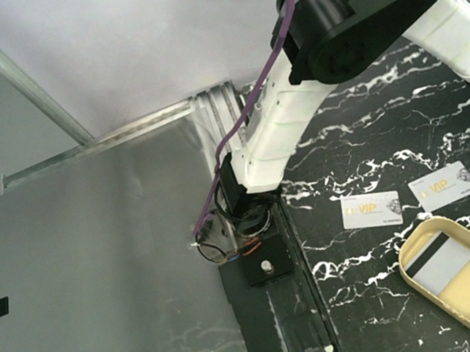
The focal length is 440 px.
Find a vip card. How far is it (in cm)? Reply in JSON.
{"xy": [442, 183], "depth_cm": 66.2}
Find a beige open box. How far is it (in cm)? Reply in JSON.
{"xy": [455, 293], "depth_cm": 59.0}
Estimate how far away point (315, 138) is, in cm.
75.7
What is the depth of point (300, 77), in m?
0.399
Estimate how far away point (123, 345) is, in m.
0.687
